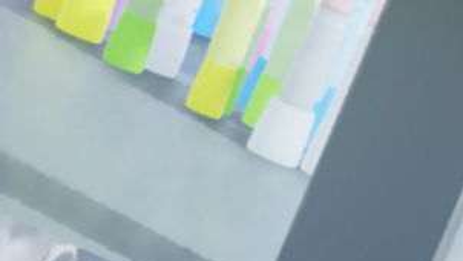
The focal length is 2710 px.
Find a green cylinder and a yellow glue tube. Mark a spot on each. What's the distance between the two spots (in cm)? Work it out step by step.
Green cylinder: pixel (131, 40), depth ~ 106.9 cm
Yellow glue tube: pixel (232, 56), depth ~ 103.8 cm
Difference in the image plane ~ 4.2 cm
Depth difference = 106.9 - 103.8 = 3.1 cm
Straight-line distance = sqrt(difference in the image plane**2 + depth difference**2) = sqrt(4.2**2 + 3.1**2) = 5.2 cm
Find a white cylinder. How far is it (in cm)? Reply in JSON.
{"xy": [307, 74], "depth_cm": 99.7}
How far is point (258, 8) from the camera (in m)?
1.038
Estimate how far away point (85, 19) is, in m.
1.104
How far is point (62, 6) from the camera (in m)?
1.127
